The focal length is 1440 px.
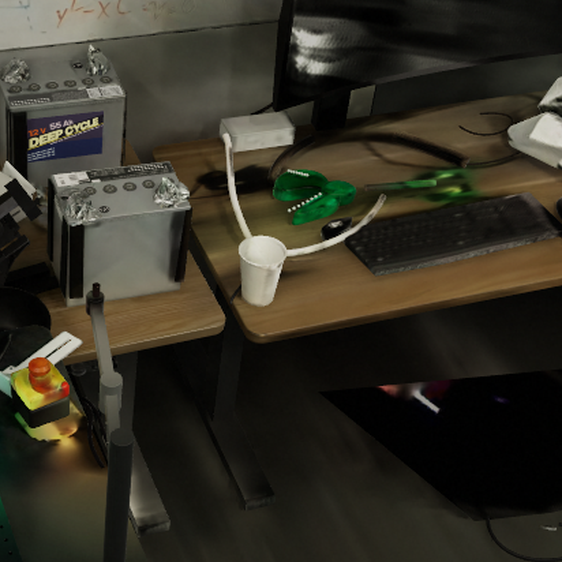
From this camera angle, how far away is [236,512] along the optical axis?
311.0 centimetres

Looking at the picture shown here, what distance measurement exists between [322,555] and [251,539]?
0.505 feet

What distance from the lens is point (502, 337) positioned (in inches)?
142.59

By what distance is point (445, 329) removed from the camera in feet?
11.877

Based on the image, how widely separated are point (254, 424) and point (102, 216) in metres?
0.922

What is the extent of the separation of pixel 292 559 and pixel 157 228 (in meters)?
0.844

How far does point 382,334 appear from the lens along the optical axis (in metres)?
3.579

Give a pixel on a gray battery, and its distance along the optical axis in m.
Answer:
(146, 238), 2.603 m

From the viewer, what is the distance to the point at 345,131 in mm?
3165

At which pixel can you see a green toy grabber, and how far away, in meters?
[326, 194], 2.928 meters

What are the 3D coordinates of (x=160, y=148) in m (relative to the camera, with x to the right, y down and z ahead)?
(-0.255, -0.281, 3.042)

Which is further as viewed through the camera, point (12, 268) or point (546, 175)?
point (546, 175)

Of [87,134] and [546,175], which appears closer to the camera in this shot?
[87,134]

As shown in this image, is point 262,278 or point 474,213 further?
point 474,213

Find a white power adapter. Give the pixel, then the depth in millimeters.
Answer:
[281,130], 3068 millimeters

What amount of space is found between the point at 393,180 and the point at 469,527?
0.779 m

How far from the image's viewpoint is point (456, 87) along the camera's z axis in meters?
3.388

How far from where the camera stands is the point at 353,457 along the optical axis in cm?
326.5

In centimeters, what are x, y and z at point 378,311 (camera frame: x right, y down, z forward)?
(18.6, 5.8, 273.8)

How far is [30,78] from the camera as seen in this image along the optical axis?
2.824 metres

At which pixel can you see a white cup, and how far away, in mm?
(255, 259), 2714 mm

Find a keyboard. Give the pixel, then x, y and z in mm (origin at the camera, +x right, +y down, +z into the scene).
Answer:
(367,244), at (172, -72, 2857)
